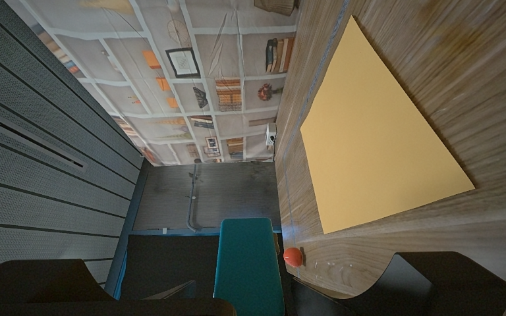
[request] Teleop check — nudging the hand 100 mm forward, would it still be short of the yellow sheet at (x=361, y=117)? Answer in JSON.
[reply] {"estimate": true}
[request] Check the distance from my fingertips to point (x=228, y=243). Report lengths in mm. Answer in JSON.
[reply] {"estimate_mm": 34}
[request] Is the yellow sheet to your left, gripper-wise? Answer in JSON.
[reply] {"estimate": false}
